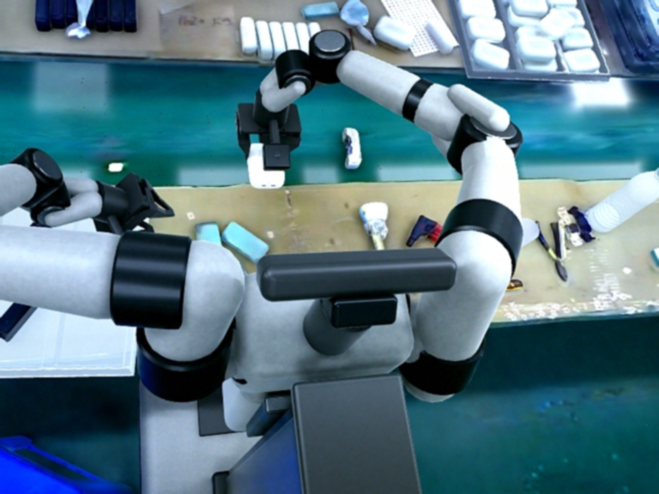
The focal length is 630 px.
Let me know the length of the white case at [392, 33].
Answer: around 0.09 metres
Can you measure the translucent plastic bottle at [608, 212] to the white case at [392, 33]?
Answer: around 0.62 metres
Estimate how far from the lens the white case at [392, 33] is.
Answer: around 1.45 metres
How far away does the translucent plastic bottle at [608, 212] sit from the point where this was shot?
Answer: around 1.33 metres
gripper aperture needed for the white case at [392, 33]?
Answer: around 0.06 metres
